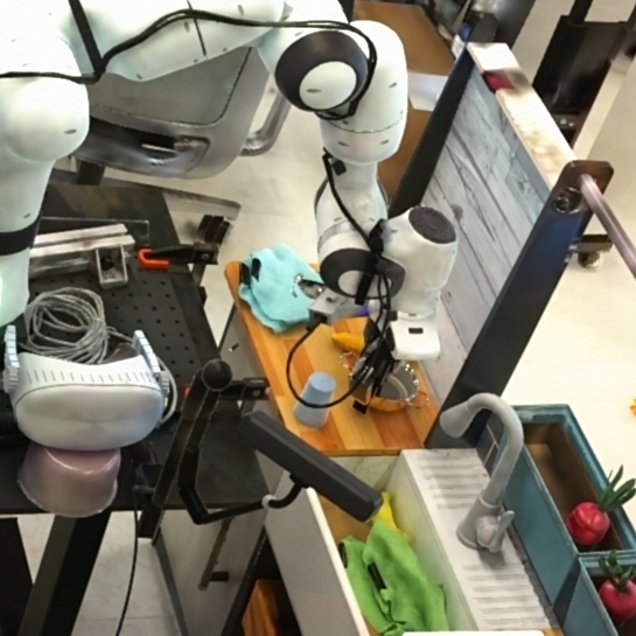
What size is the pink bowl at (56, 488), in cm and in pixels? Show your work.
True size ≈ 11.7 cm
Edge pixels: (16, 475), (116, 484)
Size in the image = √((116 − 16)² + (484 − 475)²) = 100 px
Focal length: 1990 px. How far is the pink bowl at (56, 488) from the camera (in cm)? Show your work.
Depth = focal length × true size / size in the image = 1990 × 11.7 / 100 = 232.8 cm
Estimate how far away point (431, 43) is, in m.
4.40
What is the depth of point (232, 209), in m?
3.92
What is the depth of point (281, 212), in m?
4.14
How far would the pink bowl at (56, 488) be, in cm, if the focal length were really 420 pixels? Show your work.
Depth = focal length × true size / size in the image = 420 × 11.7 / 100 = 49.1 cm
